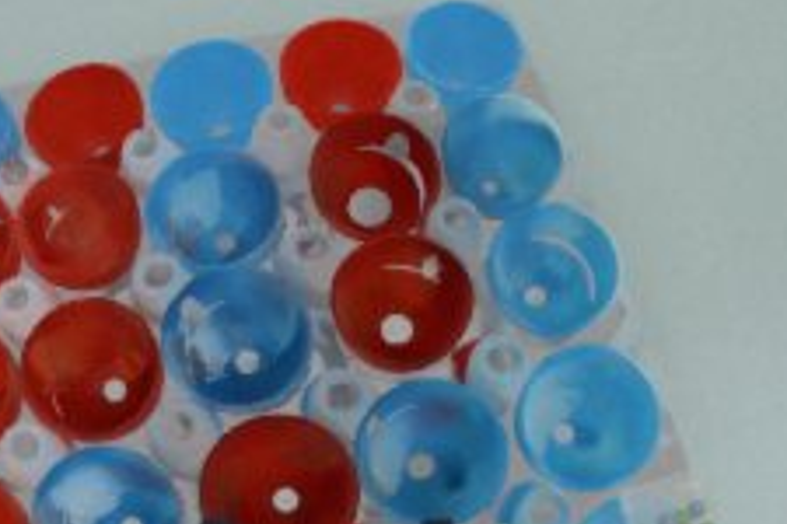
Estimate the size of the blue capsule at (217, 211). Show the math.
Actual size ~ 3.1 cm
Opposite edges: (144, 211), (283, 211)
Apparent size = 283 - 144 = 139 px
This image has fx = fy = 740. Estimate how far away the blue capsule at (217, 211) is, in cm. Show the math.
Depth = focal length * actual size / apparent size = 740 * 3.1 / 139 = 16.5 cm
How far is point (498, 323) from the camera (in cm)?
16.5
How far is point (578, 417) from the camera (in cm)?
15.2
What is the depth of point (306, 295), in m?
0.154
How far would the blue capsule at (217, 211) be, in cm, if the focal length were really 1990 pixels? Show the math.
Depth = focal length * actual size / apparent size = 1990 * 3.1 / 139 = 44.4 cm
